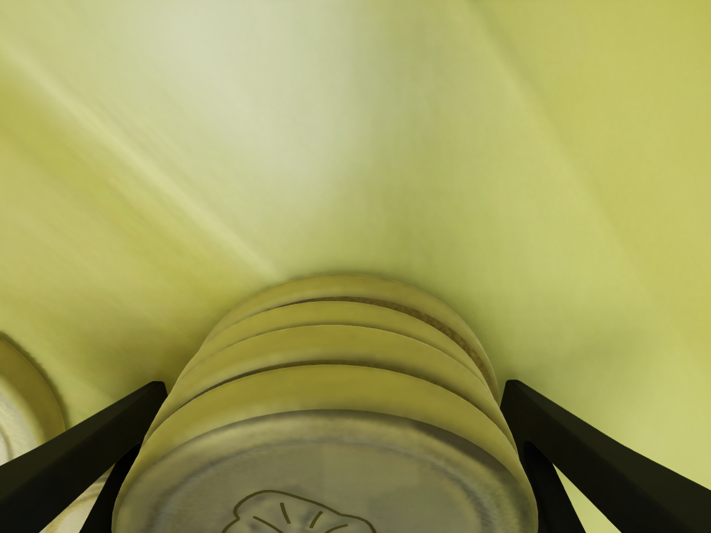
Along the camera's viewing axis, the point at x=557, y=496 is 88 millimeters out.
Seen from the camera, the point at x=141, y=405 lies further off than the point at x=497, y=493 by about 24 millimeters.
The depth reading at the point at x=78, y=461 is 70 millimeters.
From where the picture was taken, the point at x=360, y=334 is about 69 millimeters away.
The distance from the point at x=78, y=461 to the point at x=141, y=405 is 21 millimeters.
